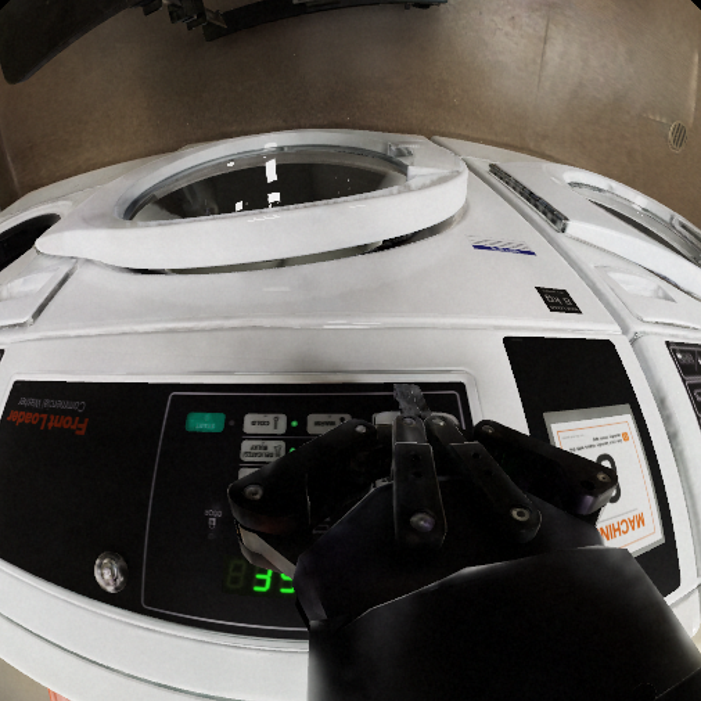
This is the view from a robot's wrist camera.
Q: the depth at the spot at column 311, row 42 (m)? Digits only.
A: 0.654
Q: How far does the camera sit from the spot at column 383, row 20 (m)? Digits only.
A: 0.609
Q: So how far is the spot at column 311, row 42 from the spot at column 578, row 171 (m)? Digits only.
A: 0.743
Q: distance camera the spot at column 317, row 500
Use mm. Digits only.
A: 107
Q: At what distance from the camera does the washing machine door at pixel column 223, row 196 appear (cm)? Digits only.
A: 55.5
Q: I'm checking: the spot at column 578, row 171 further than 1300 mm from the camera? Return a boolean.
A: false
